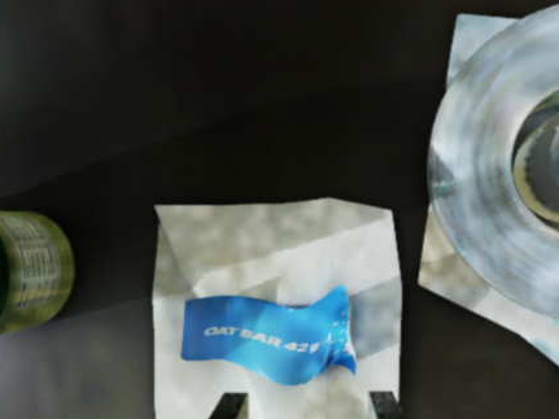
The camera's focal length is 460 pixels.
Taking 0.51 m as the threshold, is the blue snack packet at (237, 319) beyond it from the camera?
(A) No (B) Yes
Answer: (A) No
